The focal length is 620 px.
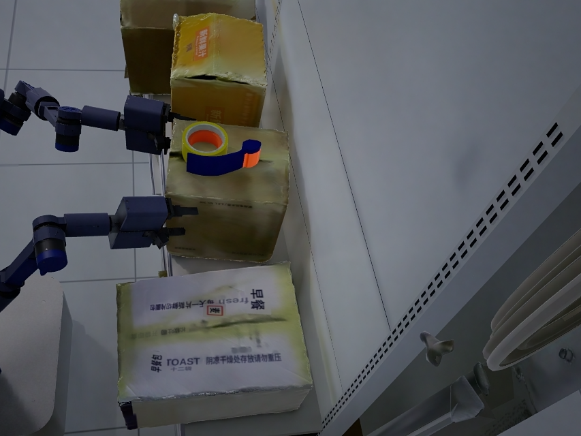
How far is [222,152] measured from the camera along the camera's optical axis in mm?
1274

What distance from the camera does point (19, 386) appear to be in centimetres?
190.5

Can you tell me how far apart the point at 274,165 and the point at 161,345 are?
0.44 m

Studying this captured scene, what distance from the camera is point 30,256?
1.15 meters

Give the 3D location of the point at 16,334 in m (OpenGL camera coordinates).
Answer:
(-0.895, -0.382, -1.991)

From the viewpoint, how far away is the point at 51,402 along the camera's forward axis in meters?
1.90

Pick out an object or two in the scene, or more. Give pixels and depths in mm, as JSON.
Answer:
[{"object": "white cardboard box", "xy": [191, 323], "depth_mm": 1249}]

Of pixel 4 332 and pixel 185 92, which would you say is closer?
pixel 185 92

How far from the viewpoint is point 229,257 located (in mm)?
1493

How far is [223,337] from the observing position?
124.4 centimetres

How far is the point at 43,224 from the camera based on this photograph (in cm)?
114.9

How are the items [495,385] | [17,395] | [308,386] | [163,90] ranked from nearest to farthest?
[495,385] < [308,386] < [163,90] < [17,395]

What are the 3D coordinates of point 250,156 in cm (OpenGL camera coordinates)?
(-8.3, 12.9, -128.8)

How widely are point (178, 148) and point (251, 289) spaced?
1.107 feet

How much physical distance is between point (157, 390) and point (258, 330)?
0.763ft

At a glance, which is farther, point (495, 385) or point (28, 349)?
point (28, 349)

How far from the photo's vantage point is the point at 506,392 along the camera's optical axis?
823 millimetres

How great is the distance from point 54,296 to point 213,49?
1148 millimetres
